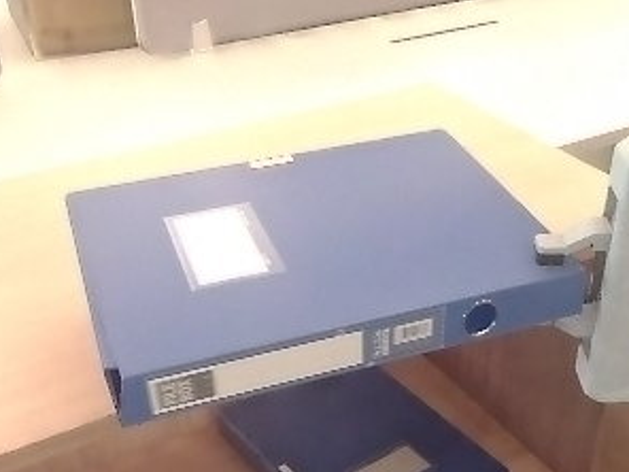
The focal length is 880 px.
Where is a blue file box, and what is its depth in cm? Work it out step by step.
Location: (198, 266)
Opposite edges: (89, 311), (527, 210)
Size in the image = √((527 − 89)² + (311 − 210)²) = 449 px
True size ≈ 31.5 cm
Distance = focal length × true size ÷ size in the image = 880 × 31.5 ÷ 449 = 61.7 cm
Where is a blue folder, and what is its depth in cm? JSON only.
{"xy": [379, 460], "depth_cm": 109.4}
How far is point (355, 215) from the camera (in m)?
0.64
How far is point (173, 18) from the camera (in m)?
1.62
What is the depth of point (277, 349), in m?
0.53
